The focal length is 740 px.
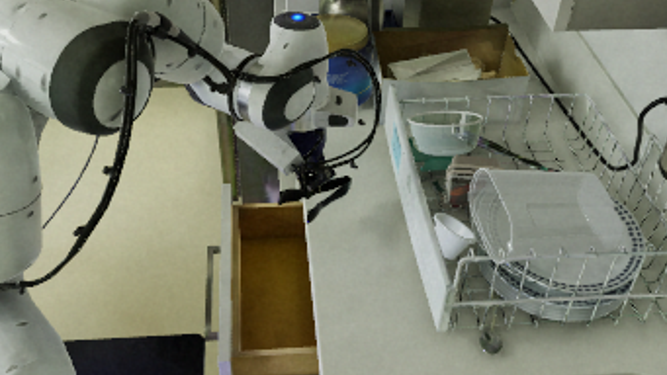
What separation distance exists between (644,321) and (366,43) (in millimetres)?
808

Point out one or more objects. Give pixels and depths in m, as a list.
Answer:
- dish rack (423, 223): 1.198 m

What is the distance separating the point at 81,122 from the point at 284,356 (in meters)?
0.670

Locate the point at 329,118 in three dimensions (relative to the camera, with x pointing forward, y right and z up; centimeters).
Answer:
(115.8, -0.6, 10.7)

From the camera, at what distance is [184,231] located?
256.5 centimetres

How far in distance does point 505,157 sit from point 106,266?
4.775 ft

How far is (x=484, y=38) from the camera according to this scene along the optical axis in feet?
5.634

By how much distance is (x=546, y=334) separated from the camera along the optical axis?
1.177m

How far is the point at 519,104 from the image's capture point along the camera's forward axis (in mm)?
1601

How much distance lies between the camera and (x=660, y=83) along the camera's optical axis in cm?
132.5

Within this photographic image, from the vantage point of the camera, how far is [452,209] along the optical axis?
140.2 centimetres

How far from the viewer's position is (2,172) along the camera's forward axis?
67.5 cm

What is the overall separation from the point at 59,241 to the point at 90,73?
201.5 centimetres

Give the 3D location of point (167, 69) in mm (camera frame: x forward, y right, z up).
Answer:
(824, -184, 130)

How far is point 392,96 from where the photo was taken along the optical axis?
1472mm
